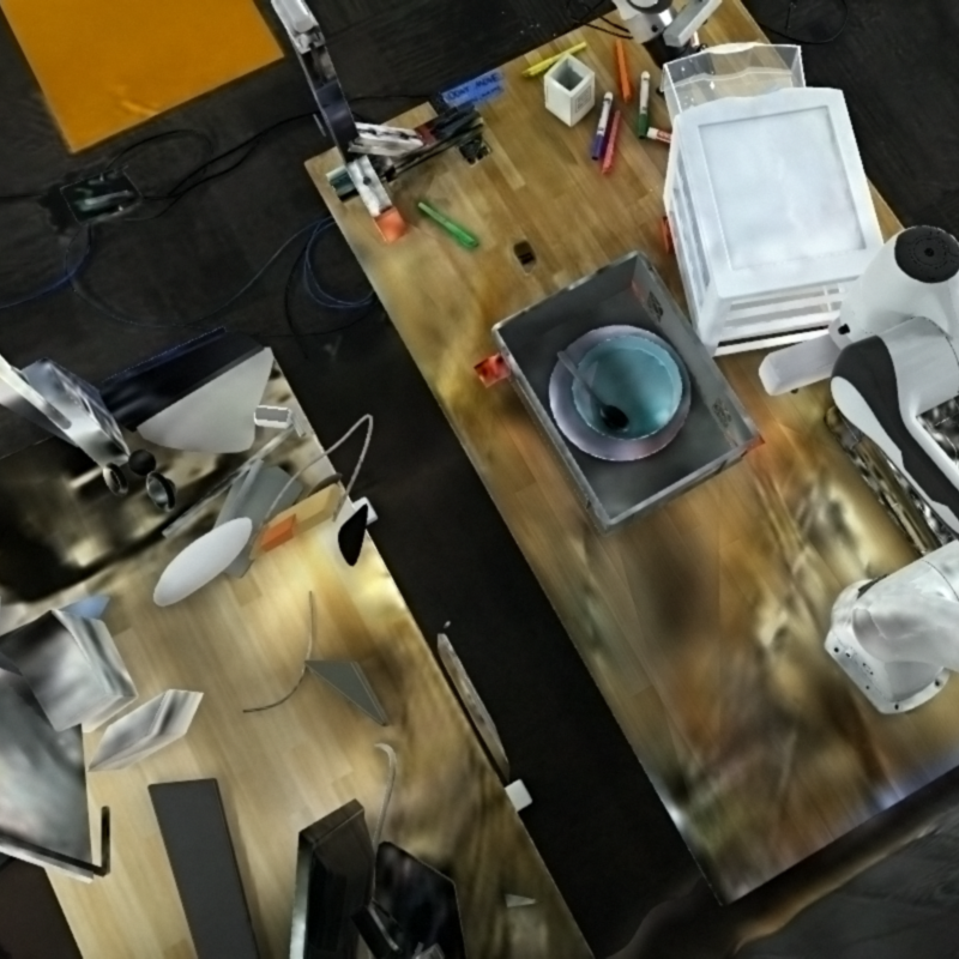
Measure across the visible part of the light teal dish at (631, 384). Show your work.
True size ≈ 18.7 cm
Opposite edges: (589, 425), (665, 350)
Size in the image = √((665 − 589)² + (425 − 350)²) = 107 px
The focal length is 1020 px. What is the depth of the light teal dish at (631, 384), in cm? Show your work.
Depth = focal length × true size / size in the image = 1020 × 18.7 / 107 = 178.3 cm
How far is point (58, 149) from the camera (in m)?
2.709
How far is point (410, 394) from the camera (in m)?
2.578
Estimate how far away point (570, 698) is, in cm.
241.0
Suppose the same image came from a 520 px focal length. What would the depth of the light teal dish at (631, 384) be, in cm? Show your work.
Depth = focal length × true size / size in the image = 520 × 18.7 / 107 = 90.9 cm
